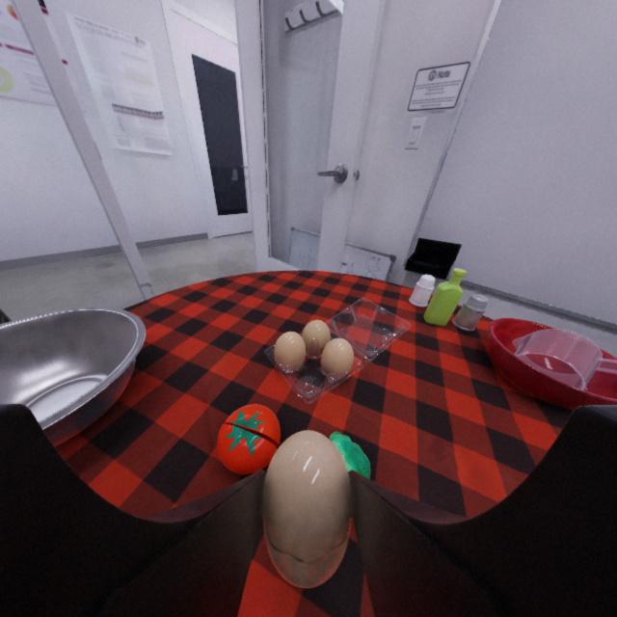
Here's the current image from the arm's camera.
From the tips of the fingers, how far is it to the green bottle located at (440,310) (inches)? 16.4 inches.
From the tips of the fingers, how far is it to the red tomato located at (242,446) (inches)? 4.1 inches.
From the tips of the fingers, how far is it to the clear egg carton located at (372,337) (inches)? 10.9 inches.
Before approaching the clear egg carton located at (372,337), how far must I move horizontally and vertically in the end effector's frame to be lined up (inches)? Right: 4.5 inches, down: 0.6 inches.
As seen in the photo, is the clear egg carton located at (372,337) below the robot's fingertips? No.
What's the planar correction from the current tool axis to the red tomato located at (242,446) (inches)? Left: 2.3 inches, down: 2.0 inches.
